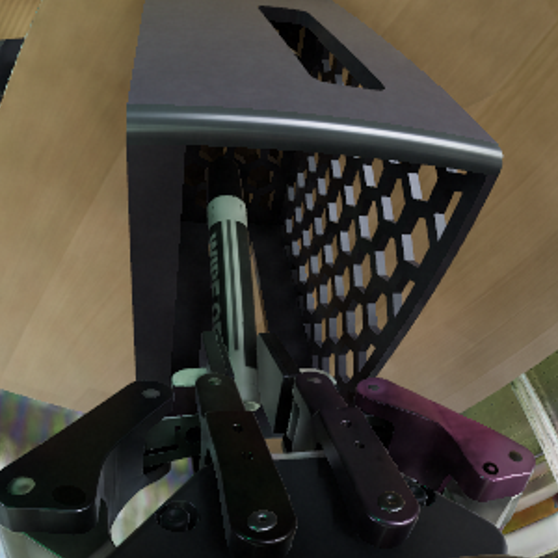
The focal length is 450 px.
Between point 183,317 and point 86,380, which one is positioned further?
point 86,380

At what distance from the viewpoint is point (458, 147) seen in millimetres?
87

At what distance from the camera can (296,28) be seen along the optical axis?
0.594 ft

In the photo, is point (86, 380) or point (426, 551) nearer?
point (426, 551)

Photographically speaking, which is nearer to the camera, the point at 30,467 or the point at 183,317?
the point at 30,467

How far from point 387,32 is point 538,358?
452mm

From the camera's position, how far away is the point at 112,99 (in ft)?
0.638

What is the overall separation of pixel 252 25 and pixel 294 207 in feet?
0.392

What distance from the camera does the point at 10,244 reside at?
244 millimetres

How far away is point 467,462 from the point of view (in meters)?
0.100

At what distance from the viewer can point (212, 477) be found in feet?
0.292

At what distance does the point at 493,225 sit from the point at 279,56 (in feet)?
0.861

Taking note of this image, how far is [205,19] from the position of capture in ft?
0.385

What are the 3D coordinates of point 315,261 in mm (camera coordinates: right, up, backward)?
(17, 8, -208)

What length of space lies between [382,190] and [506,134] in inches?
6.66

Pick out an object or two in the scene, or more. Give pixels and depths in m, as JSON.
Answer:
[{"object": "marker", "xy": [240, 313], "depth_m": 0.174}, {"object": "black basket", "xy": [192, 34], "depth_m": 0.105}]

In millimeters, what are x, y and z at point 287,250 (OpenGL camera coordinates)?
(5, 16, -249)

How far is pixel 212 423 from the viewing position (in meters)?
0.097
